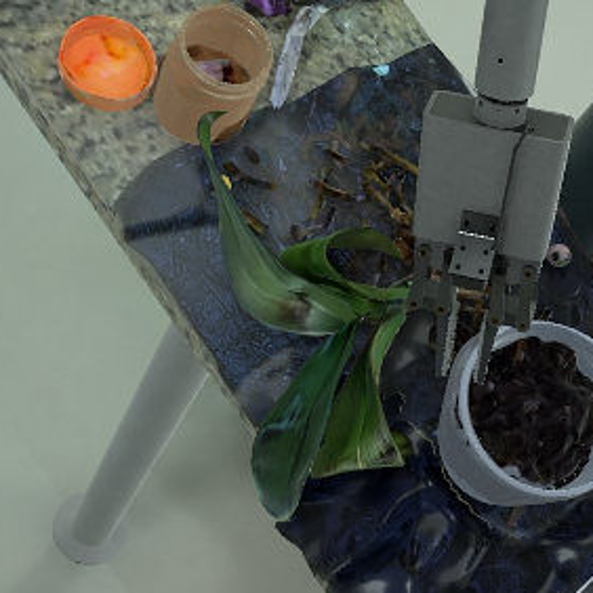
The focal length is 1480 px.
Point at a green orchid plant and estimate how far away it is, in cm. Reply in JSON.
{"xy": [301, 415], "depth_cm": 112.3}
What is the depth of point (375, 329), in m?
1.174
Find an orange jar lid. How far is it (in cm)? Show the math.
Location: (97, 68)
Endpoints: (61, 40), (151, 85)
Span in pixels = √((151 - 61)² + (85 - 40)²) = 101 px
Real span ≈ 7.9 cm
Depth = focal length · real span / span in pixels = 1480 · 7.9 / 101 = 115.8 cm
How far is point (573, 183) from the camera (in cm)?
180.8
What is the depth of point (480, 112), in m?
0.974
